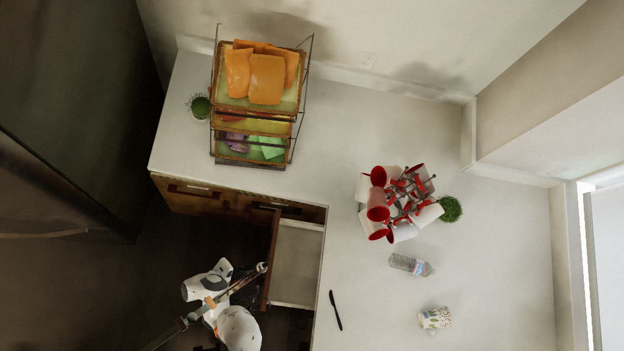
the orange chip bags at [259, 85] observed depth (m) = 1.5
range to the orange chip bag at [238, 82] (m) = 1.5
3D distance between pixel [527, 285] and the snack rack at [214, 49] (m) = 1.6
how much farther the patterned paper cup at [429, 321] is than the snack rack at [214, 49] (m) = 0.3
